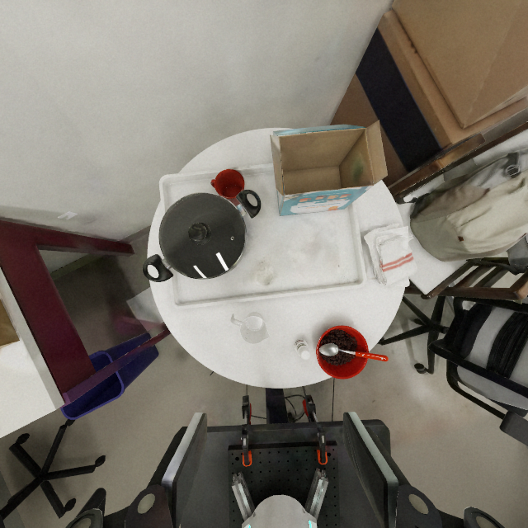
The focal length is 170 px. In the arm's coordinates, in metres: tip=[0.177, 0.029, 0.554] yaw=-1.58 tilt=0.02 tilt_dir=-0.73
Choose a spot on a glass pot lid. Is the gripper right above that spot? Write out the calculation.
Glass pot lid: at (219, 233)
Going straight down, the gripper lands at: (264, 298)
Offset right in the image: about -0.122 m
Offset up in the image: about 0.196 m
Image right, in the arm's axes = (cos(yaw), sin(yaw)) = (cos(-1.58), sin(-1.58)) = (-0.009, -1.000)
Image up, in the arm's axes = (-sin(yaw), cos(yaw)) = (1.000, -0.009)
Move = offset right * image right + offset up * image up = -0.122 * (-0.009, -1.000) + 0.196 * (1.000, -0.009) = (0.197, 0.120) m
Target = tip + move = (0.177, 0.029) + (0.197, 0.120) = (0.374, 0.149) m
Length of the move = sqrt(0.197^2 + 0.120^2) = 0.231 m
Lined up (within 0.02 m)? 0.231 >= 0.02, so no
